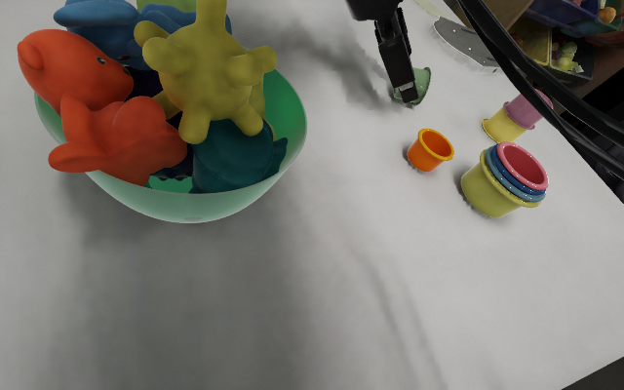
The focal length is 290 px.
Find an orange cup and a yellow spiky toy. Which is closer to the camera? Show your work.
Orange cup: pixel (436, 151), depth ≈ 36.8 cm
Yellow spiky toy: pixel (220, 84), depth ≈ 13.7 cm
Comparison: 13.7 < 36.8
Answer: yellow spiky toy
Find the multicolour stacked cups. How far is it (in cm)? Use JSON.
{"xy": [477, 189], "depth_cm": 34.2}
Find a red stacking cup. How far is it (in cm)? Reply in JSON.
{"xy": [531, 170], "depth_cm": 34.4}
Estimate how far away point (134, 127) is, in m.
0.124
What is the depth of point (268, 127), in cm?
18.9
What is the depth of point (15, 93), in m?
0.231
